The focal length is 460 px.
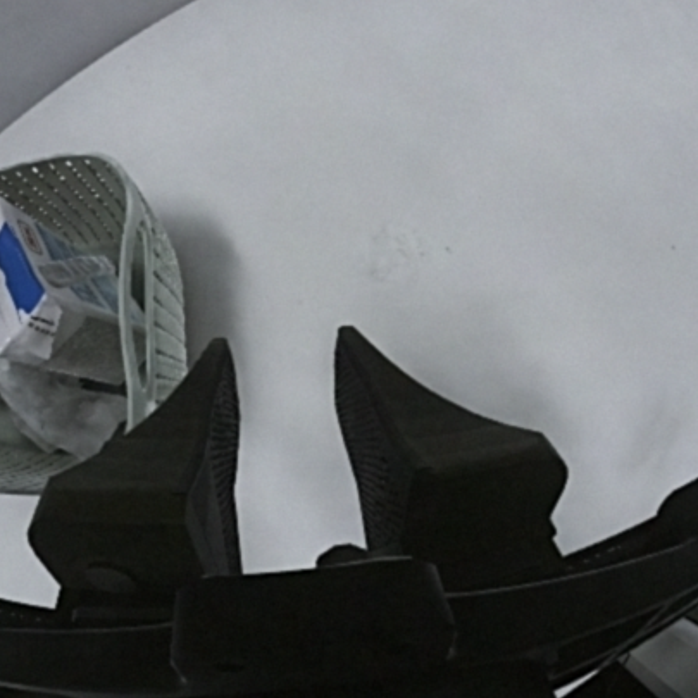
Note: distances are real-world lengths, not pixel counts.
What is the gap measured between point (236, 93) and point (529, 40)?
0.221 m

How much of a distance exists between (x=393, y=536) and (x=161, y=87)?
33.0 cm

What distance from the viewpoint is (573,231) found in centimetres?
24.7

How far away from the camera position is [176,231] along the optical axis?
0.257 meters

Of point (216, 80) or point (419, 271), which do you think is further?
point (216, 80)

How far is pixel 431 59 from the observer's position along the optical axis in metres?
0.266

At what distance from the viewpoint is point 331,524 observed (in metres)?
0.234

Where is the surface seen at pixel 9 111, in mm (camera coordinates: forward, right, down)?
(268, -283, -185)

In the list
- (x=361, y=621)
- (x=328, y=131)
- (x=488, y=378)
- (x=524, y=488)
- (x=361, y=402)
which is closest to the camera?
(x=361, y=621)

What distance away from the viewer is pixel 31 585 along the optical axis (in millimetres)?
233

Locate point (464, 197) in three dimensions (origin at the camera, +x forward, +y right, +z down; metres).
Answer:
(0.253, 0.069, -0.086)

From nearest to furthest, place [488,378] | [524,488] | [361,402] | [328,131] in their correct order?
[524,488], [361,402], [488,378], [328,131]

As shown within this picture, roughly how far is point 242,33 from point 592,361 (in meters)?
0.327

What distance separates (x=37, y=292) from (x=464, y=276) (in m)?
0.209

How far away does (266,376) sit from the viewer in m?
0.245

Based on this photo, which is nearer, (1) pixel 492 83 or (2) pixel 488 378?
(2) pixel 488 378

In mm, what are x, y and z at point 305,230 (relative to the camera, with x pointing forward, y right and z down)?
(254, -24, -68)

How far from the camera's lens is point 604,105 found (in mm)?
257

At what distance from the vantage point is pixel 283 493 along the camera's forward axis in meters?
0.237

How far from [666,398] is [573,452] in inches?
2.77

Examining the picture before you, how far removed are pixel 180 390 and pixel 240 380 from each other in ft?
0.526

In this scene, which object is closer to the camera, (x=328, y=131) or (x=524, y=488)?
(x=524, y=488)

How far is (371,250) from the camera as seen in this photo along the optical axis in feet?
0.824
